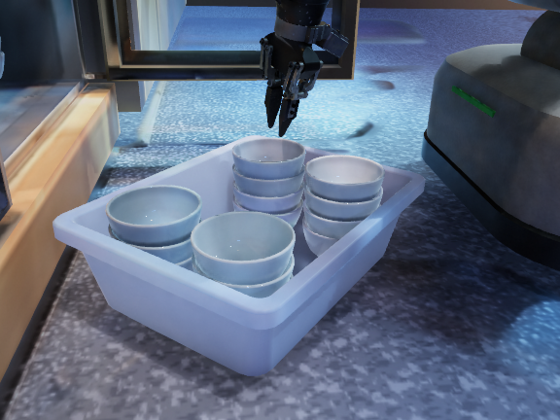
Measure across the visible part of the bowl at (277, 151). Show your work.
Actual size ≈ 10.5 cm
Opposite edges: (233, 158), (304, 158)
Size in pixels = 304 - 233 = 71 px
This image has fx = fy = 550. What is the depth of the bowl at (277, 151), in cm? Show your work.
Depth = focal length * actual size / size in pixels = 550 * 10.5 / 71 = 81.3 cm
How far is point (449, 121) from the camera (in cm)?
95.3
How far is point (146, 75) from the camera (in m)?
1.03
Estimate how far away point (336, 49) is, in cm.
71.1
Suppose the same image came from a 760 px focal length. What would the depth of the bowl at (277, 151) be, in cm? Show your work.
Depth = focal length * actual size / size in pixels = 760 * 10.5 / 71 = 112.4 cm
